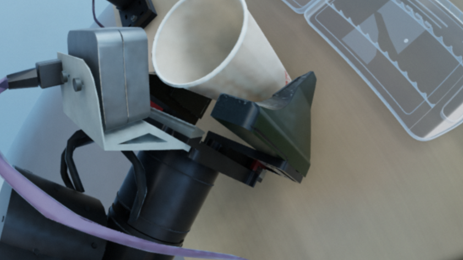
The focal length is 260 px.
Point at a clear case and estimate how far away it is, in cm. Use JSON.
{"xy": [439, 49], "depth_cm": 20.2}
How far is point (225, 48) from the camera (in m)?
0.237
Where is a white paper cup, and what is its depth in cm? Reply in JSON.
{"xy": [216, 61], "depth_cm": 23.9}
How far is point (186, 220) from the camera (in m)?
0.156
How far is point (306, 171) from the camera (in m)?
0.177
